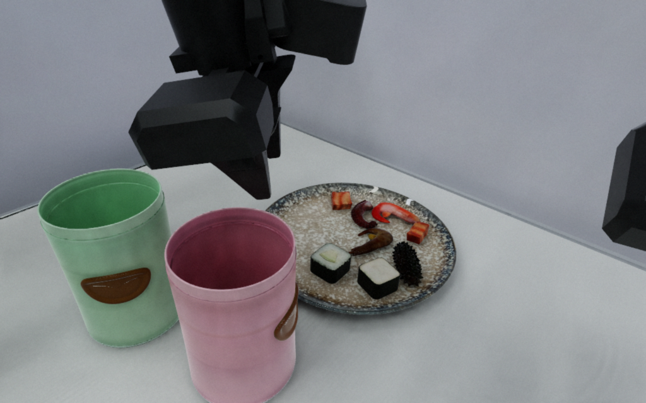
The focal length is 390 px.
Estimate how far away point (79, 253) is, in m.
0.338
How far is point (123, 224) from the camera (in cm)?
33.8
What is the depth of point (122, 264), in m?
0.355
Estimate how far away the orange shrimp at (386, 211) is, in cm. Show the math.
Real size ≈ 6.2 cm
Opposite edges: (371, 211), (413, 213)
Size in the image = √((413 − 371)² + (213 − 211)²) = 42 px
Depth = focal length × real size / size in the image = 390 × 6.2 / 42 = 57.6 cm
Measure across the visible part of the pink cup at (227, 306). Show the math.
Real size ≈ 9.8 cm
Opposite edges: (176, 309), (297, 302)
Size in the image = √((297 − 176)² + (309 − 302)²) = 121 px
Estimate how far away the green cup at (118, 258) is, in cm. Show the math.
Real size ≈ 18.7 cm
Opposite edges: (90, 172), (146, 342)
Size in the image = √((146 − 90)² + (342 − 172)²) = 179 px
Depth = focal length × real size / size in the image = 390 × 18.7 / 179 = 40.7 cm
